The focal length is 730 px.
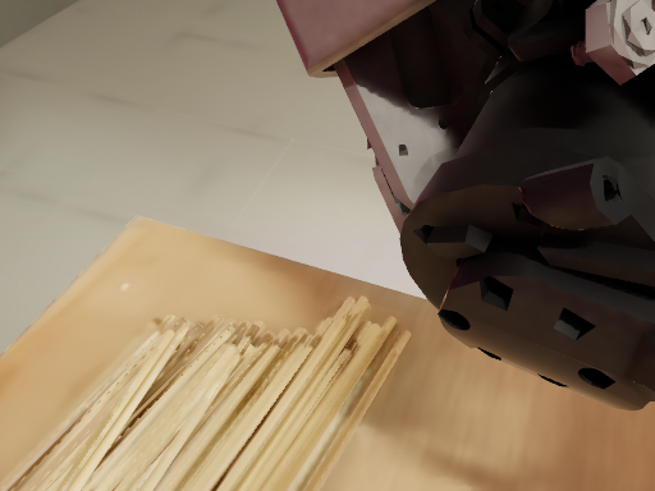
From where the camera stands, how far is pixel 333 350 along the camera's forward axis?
0.301 meters

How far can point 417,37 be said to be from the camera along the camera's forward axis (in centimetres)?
18.8

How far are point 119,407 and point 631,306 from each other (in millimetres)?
204

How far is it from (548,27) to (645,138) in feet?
0.097

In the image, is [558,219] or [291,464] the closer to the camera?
[558,219]

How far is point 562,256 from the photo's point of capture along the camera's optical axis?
11.9 cm

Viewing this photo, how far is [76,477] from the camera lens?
0.812ft

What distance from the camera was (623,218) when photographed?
0.108 meters

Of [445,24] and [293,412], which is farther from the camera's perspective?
[293,412]

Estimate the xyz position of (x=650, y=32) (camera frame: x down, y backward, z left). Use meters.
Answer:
(-0.031, -0.107, -0.047)

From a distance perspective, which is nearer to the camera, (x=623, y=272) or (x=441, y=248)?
(x=623, y=272)

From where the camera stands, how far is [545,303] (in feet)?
0.405

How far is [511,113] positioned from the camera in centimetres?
13.7

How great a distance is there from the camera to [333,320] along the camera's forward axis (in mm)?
312

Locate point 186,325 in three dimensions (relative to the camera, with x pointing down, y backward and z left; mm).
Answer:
(33, -303, 58)

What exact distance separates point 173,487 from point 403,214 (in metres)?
0.138

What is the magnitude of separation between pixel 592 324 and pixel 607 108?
0.124 feet
